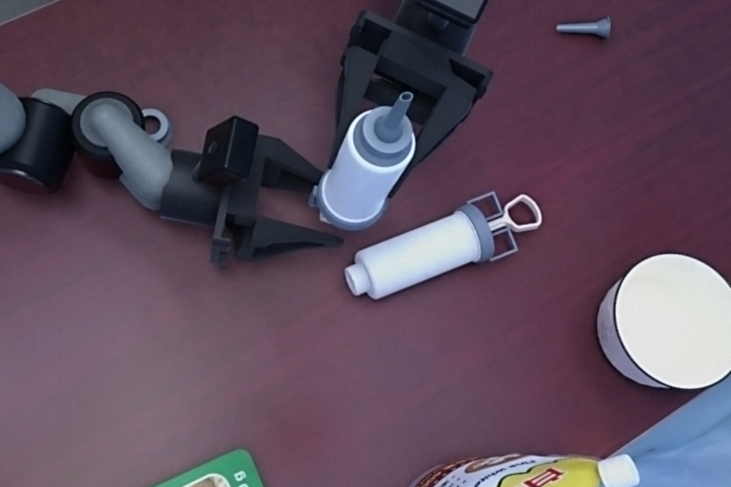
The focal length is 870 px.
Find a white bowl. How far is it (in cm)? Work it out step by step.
Location: (660, 301)
Edge pixels: (664, 252), (664, 387)
Size in the image = 387 − 252 = 135 px
Real size ≈ 11.6 cm
Depth = focal length × real size ÷ size in the image = 870 × 11.6 ÷ 135 = 74.8 cm
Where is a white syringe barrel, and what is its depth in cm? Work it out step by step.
Location: (403, 270)
Edge pixels: (348, 284), (475, 232)
Size in the image = √((475 − 348)² + (284 − 232)²) = 137 px
Real size ≈ 11.8 cm
Depth = focal length × real size ÷ size in the image = 870 × 11.8 ÷ 137 = 74.9 cm
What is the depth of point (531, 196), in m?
0.812
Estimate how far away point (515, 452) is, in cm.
74.4
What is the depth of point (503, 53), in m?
0.851
